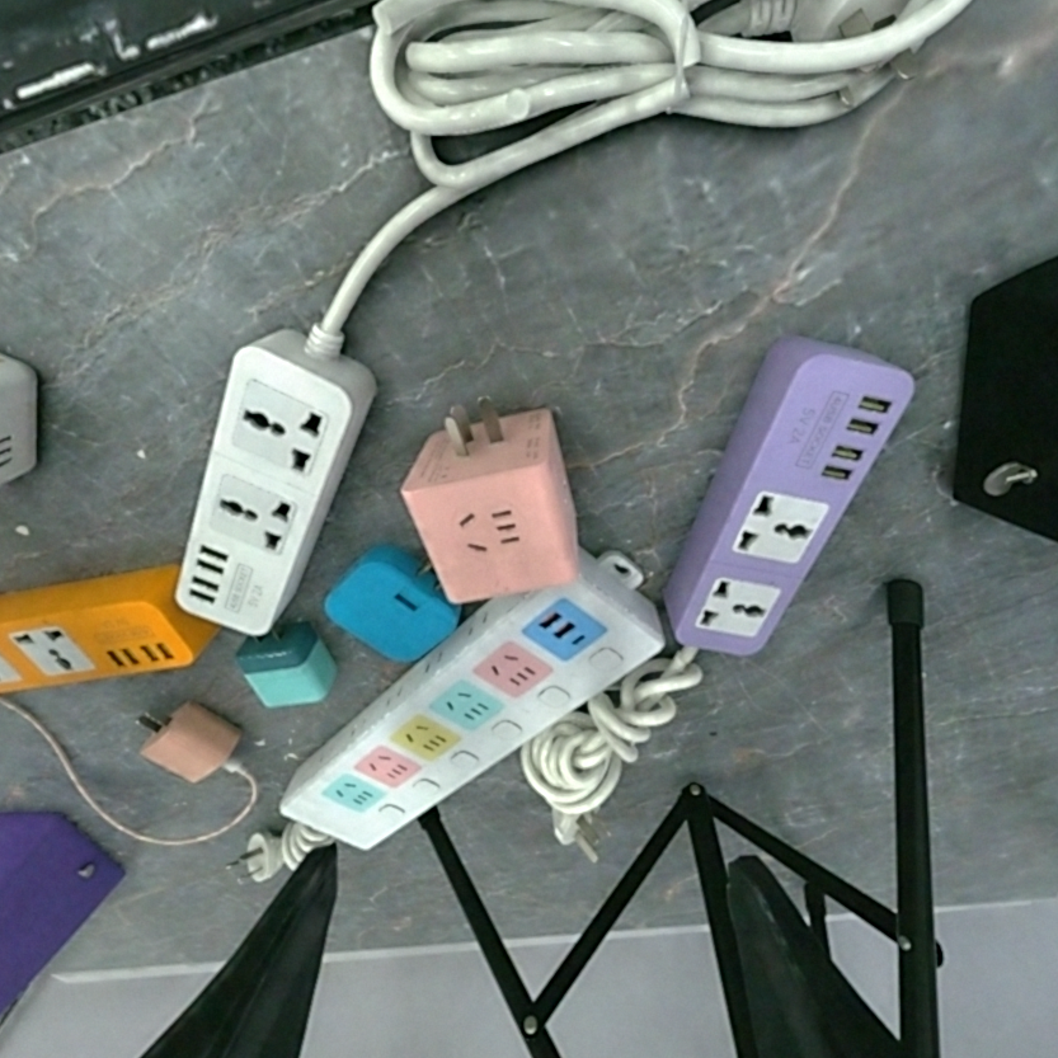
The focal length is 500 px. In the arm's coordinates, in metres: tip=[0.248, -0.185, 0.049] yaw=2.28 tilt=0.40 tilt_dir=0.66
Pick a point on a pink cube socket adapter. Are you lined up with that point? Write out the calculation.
Pink cube socket adapter: at (517, 499)
Where the gripper would land: (540, 588)
Offset right in the picture ≈ -0.009 m
Offset up in the picture ≈ 0.043 m
Picture right, in the arm's axes = (cos(yaw), sin(yaw)) = (cos(2.28), sin(2.28)) = (-0.651, 0.759)
Picture up, in the arm's axes = (-sin(yaw), cos(yaw)) = (-0.759, -0.651)
Move = offset right × picture right + offset up × picture up = -0.009 × (-0.651, 0.759) + 0.043 × (-0.759, -0.651) = (-0.027, -0.035) m
Goal = tip + move = (0.248, -0.185) + (-0.027, -0.035) = (0.221, -0.220) m
Distance to move = √((-0.027)² + (-0.035)²) = 0.044 m
Lined up (within 0.02 m)? 0.044 ≥ 0.02, so no
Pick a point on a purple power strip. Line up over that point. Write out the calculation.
Purple power strip: at (780, 530)
Where the gripper would land: (540, 588)
Offset right in the picture ≈ 0.111 m
Offset up in the picture ≈ 0.011 m
Picture right, in the arm's axes = (cos(yaw), sin(yaw)) = (cos(2.28), sin(2.28)) = (-0.651, 0.759)
Picture up, in the arm's axes = (-sin(yaw), cos(yaw)) = (-0.759, -0.651)
Move = offset right × picture right + offset up × picture up = 0.111 × (-0.651, 0.759) + 0.011 × (-0.759, -0.651) = (-0.081, 0.077) m
Goal = tip + move = (0.248, -0.185) + (-0.081, 0.077) = (0.167, -0.108) m
Distance to move = √((-0.081)² + 0.077²) = 0.112 m
Already lined up (within 0.02 m)? 0.112 ≥ 0.02, so no
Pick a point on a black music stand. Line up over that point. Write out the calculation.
Black music stand: at (530, 1024)
Where the gripper would land: (540, 588)
Offset right in the picture ≈ -0.003 m
Offset up in the picture ≈ -0.234 m
Picture right, in the arm's axes = (cos(yaw), sin(yaw)) = (cos(2.28), sin(2.28)) = (-0.651, 0.759)
Picture up, in the arm's axes = (-sin(yaw), cos(yaw)) = (-0.759, -0.651)
Move = offset right × picture right + offset up × picture up = -0.003 × (-0.651, 0.759) + (-0.234) × (-0.759, -0.651) = (0.180, 0.150) m
Goal = tip + move = (0.248, -0.185) + (0.180, 0.150) = (0.428, -0.035) m
Distance to move = √(0.180² + 0.150²) = 0.234 m
Already lined up (within 0.02 m)? 0.234 ≥ 0.02, so no
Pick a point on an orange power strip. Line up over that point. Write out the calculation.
Orange power strip: at (90, 634)
Where the gripper would land: (540, 588)
Offset right in the picture ≈ -0.246 m
Offset up in the picture ≈ -0.063 m
Picture right, in the arm's axes = (cos(yaw), sin(yaw)) = (cos(2.28), sin(2.28)) = (-0.651, 0.759)
Picture up, in the arm's axes = (-sin(yaw), cos(yaw)) = (-0.759, -0.651)
Move = offset right × picture right + offset up × picture up = -0.246 × (-0.651, 0.759) + (-0.063) × (-0.759, -0.651) = (0.208, -0.146) m
Goal = tip + move = (0.248, -0.185) + (0.208, -0.146) = (0.456, -0.331) m
Distance to move = √(0.208² + (-0.146)²) = 0.254 m
Already lined up (within 0.02 m)? 0.254 ≥ 0.02, so no
